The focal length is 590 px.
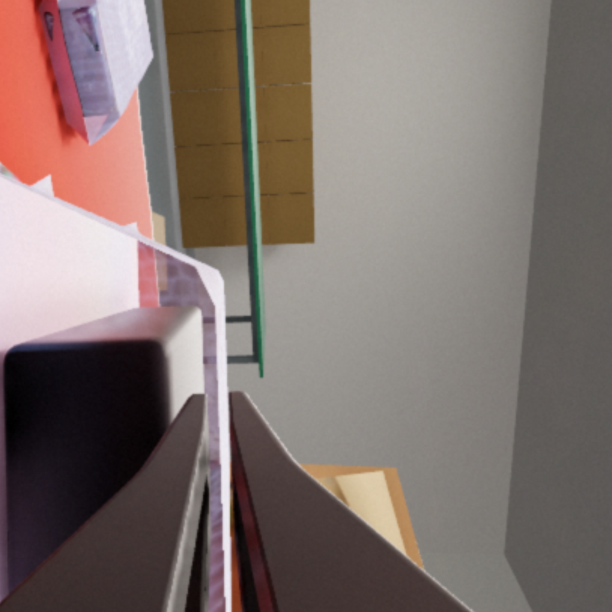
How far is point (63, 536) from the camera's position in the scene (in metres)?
0.113

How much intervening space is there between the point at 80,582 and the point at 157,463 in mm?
26

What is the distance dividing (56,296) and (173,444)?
0.088 metres

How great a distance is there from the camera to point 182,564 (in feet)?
0.209

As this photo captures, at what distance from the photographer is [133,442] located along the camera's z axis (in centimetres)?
11.4

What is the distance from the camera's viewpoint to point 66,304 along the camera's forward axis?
0.544ft

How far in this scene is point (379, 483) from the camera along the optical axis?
68.6 cm

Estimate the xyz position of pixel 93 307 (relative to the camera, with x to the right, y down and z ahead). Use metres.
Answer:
(-0.076, 0.001, 0.200)

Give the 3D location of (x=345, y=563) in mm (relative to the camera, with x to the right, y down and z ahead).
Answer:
(3, 24, 59)

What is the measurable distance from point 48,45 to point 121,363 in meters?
0.330

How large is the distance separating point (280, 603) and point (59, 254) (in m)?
0.132

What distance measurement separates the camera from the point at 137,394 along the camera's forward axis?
0.114m

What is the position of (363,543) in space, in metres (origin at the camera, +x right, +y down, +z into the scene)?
(0.005, 0.024, 0.062)

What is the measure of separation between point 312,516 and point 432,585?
0.015 meters

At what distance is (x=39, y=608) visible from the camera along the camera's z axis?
0.051 meters

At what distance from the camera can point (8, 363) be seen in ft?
0.363

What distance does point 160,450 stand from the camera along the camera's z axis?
8.4 cm
